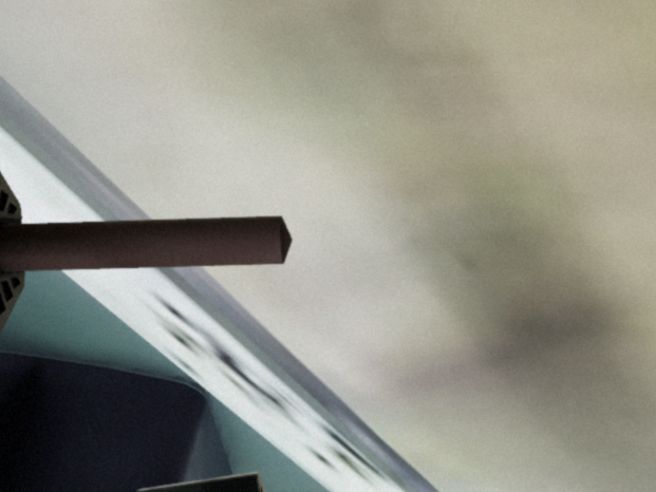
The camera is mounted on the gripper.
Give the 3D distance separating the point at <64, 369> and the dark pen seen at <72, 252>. Close to 13.4 inches.
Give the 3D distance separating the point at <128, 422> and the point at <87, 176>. Close to 6.3 inches.
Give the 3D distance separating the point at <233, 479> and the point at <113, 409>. Close to 12.2 inches.
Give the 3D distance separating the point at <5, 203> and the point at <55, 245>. Close to 0.7 inches.
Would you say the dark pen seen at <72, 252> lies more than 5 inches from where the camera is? yes
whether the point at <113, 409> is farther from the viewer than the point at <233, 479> yes
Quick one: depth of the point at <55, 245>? It's 7.5 inches away.
